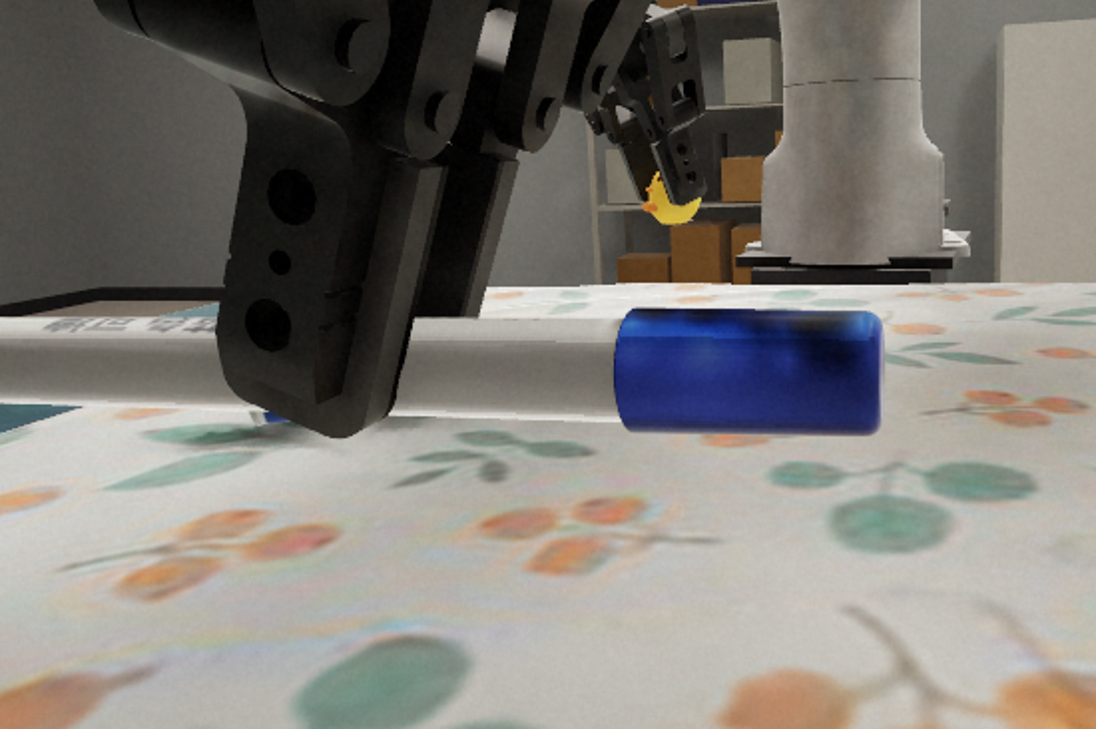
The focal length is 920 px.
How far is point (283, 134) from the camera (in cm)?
10.3
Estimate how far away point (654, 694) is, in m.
0.166
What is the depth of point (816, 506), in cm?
24.8
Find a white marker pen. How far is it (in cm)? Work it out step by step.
Position in the image: (34, 363)
Endpoints: (92, 318), (92, 405)
Span in pixels = 405 - 318 = 87 px
Real span ≈ 1.3 cm
Distance from the camera = focal length · real span / span in pixels = 920 · 1.3 / 87 = 13.7 cm
